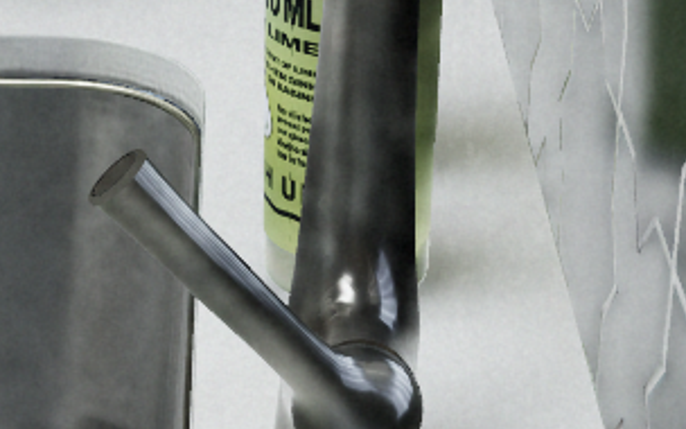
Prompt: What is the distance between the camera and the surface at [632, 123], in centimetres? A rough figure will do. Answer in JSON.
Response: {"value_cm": 71}

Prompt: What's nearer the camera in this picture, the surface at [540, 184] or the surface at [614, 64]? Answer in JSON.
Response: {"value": "surface at [614, 64]"}

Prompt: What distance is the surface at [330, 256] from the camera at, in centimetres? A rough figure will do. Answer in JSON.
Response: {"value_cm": 69}

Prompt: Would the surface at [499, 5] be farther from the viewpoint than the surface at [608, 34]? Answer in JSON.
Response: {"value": true}

